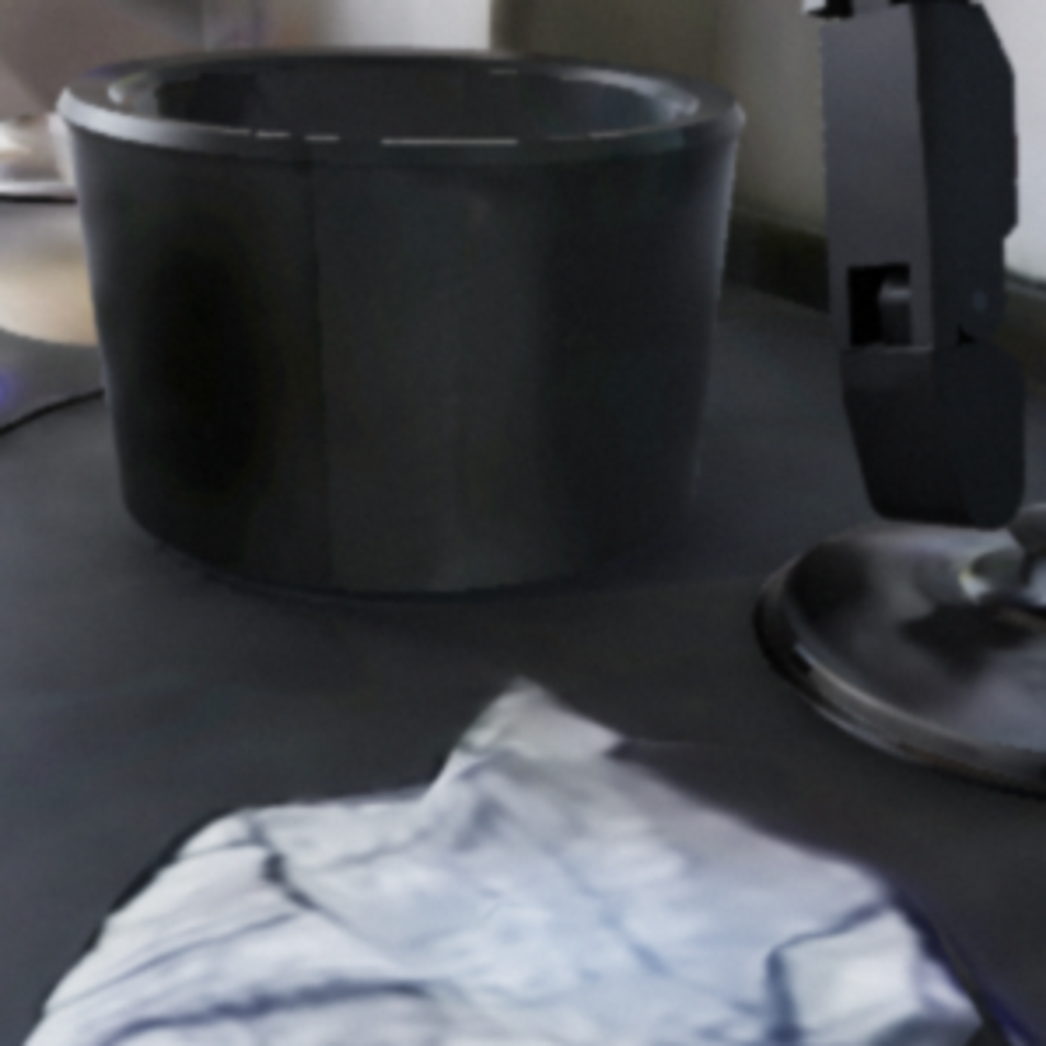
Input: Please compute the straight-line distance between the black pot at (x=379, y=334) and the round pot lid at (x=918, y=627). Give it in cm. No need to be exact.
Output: approx 19 centimetres
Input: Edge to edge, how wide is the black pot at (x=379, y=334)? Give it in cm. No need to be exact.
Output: It's about 21 centimetres across.
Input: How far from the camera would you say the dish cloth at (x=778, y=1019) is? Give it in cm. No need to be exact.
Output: Looks like 34 centimetres.
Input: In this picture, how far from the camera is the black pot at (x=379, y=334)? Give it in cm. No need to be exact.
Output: Its depth is about 48 centimetres.
